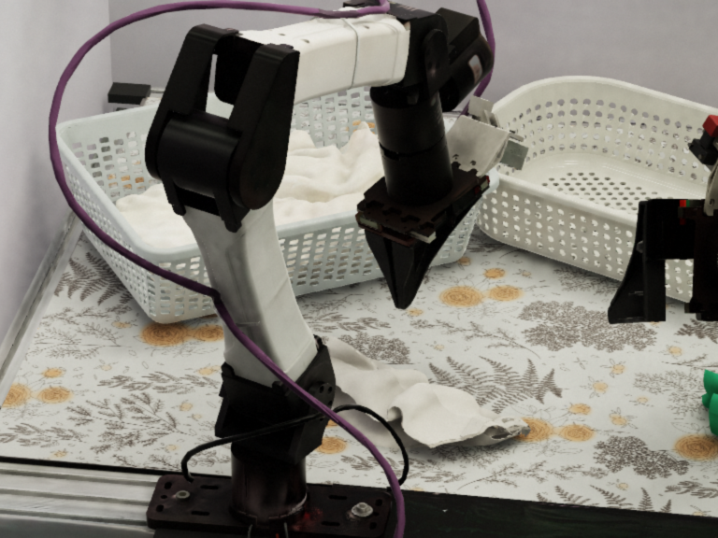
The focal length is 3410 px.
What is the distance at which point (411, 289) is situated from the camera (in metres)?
2.95

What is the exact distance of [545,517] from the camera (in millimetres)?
2855

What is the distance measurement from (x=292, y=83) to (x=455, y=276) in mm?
634

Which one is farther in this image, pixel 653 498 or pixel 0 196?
pixel 0 196

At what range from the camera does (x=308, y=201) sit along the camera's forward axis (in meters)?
3.24

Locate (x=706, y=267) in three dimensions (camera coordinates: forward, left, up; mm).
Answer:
(2812, -286, 1)

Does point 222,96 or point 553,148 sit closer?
point 222,96

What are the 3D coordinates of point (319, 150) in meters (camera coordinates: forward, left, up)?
(3.293, 0.038, 0.114)

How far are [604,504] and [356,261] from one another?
41.5 centimetres

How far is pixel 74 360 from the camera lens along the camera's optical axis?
3.08 m

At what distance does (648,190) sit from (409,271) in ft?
1.69

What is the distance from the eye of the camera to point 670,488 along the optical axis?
2898 mm

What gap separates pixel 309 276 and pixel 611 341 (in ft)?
0.94

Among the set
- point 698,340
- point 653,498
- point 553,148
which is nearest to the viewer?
point 653,498

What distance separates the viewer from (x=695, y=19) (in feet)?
11.34

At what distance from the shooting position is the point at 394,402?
9.683ft

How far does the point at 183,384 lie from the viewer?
3045mm
